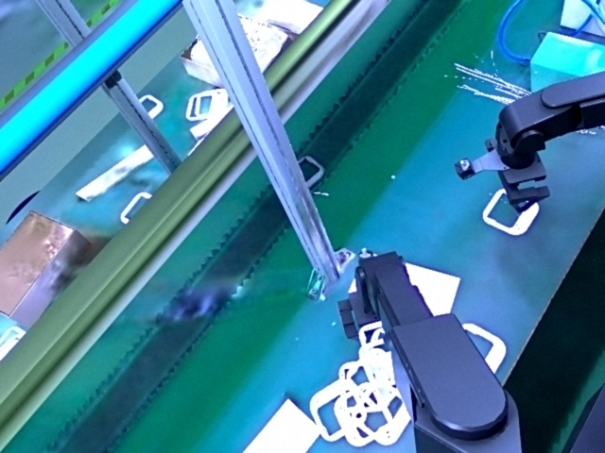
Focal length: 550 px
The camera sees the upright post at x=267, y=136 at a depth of 70 centimeters.
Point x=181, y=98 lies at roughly 146 centimeters from the camera.
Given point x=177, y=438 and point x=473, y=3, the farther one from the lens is point x=473, y=3.
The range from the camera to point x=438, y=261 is 106 centimeters.
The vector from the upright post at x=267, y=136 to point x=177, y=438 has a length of 62 centimeters.
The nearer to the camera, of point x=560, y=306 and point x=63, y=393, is point x=63, y=393.
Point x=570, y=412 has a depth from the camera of 157 centimeters.
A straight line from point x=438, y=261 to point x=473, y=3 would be 75 centimeters long.
